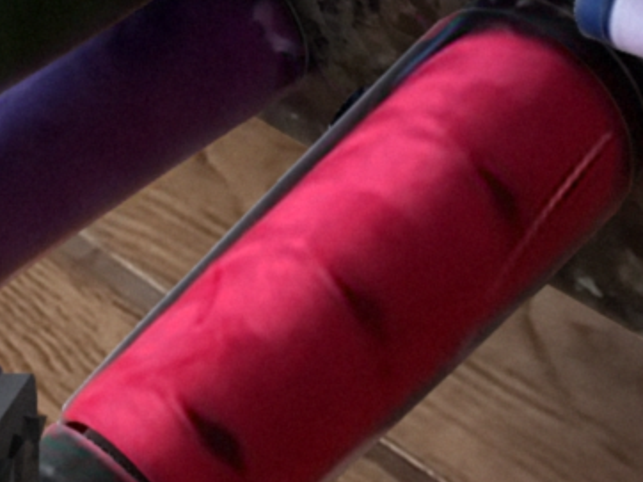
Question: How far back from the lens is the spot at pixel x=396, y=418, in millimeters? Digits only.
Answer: 227

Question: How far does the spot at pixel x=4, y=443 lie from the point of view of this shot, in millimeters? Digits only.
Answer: 81

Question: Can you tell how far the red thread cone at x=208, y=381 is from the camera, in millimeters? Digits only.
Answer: 207

